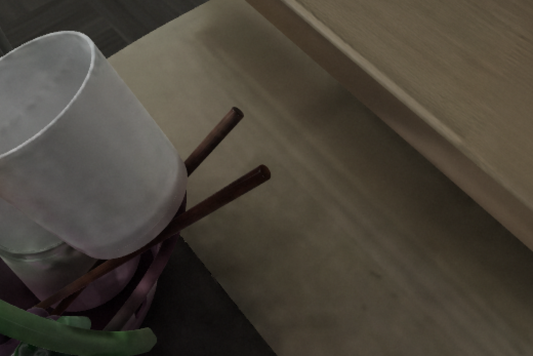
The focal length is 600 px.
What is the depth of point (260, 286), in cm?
36.3
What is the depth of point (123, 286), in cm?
35.7
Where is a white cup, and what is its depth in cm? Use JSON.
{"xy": [59, 104], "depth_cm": 28.3}
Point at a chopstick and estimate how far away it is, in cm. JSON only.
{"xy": [210, 204], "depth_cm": 26.5}
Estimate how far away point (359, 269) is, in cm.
37.1
